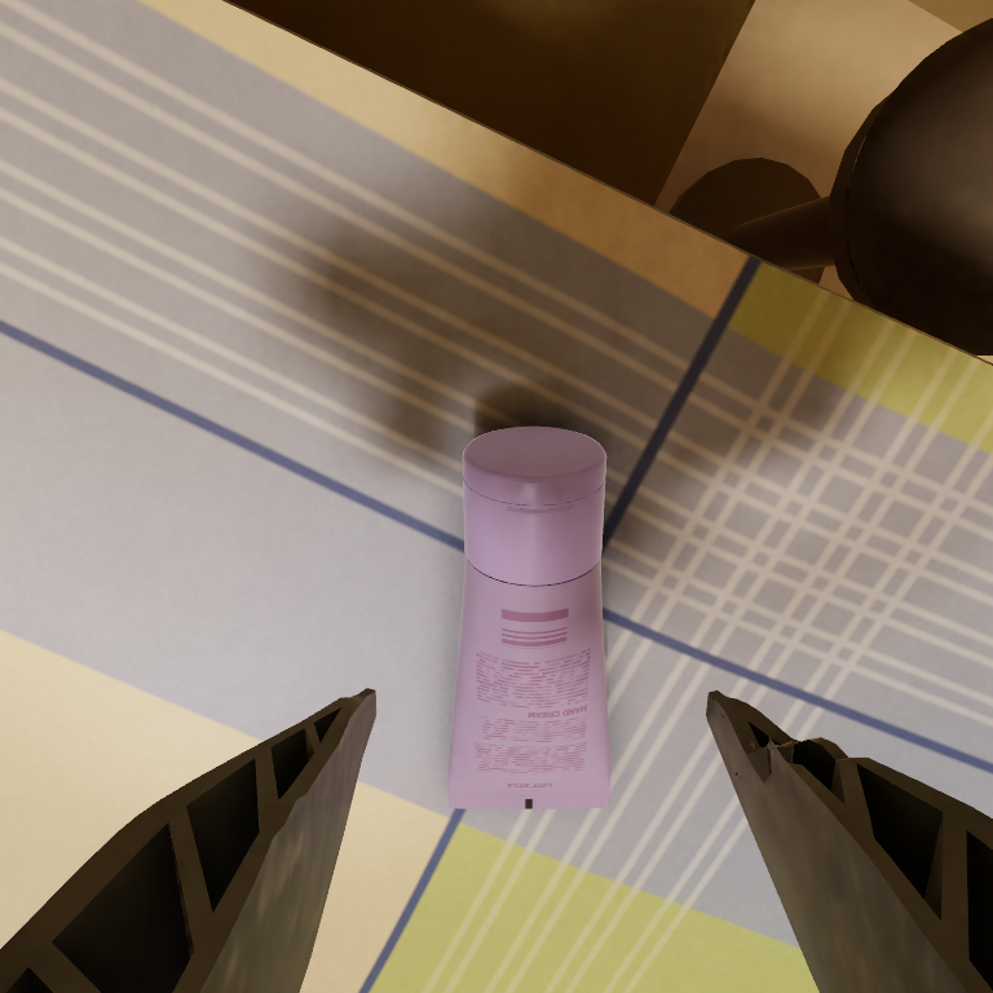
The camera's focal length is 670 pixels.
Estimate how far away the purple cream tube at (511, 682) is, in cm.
16.0
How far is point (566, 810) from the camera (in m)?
0.187
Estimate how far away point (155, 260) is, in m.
0.147
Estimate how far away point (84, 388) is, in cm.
15.5
